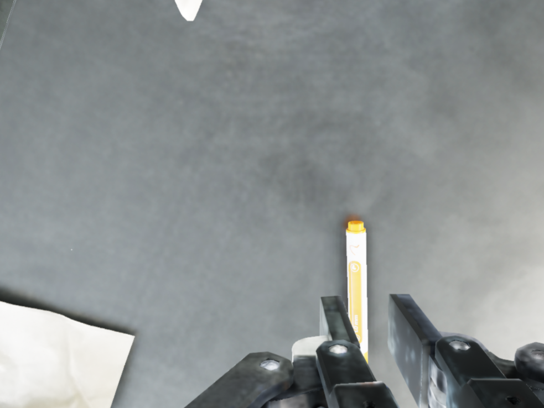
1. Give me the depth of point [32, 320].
26.0 cm
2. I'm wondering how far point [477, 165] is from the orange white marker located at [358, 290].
9.2 cm
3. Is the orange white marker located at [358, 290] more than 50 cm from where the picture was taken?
no
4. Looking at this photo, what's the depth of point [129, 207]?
25.1 cm
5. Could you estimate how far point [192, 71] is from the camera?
23.6 cm
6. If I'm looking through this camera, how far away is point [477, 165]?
24.5 cm
